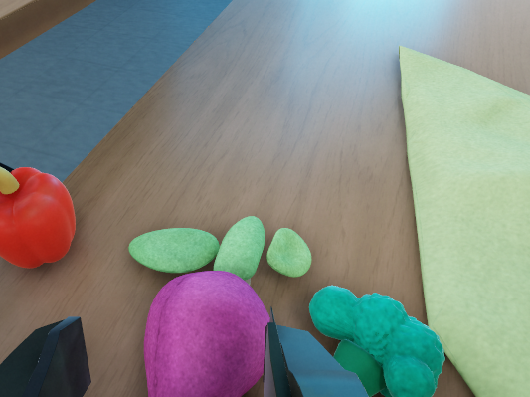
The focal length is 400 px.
the red bell pepper toy @ [44, 232] L/R of the fingertips ... left
the purple plush turnip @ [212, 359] L/R of the fingertips ... right
the spot at [298, 149] L/R of the fingertips ... right
